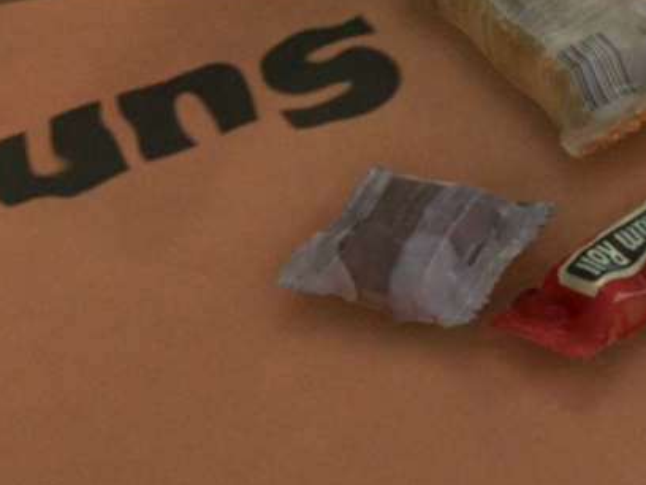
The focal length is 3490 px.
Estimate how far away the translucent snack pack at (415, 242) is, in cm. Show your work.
Actual size ≈ 3.4 cm
Opposite edges: (399, 321), (429, 180)
Size in pixels = √((429 − 399)² + (321 − 180)²) = 144 px
Depth = focal length × actual size ÷ size in pixels = 3490 × 3.4 ÷ 144 = 82.4 cm
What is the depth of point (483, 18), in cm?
84.4
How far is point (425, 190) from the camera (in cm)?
79.8
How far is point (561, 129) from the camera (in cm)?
82.1
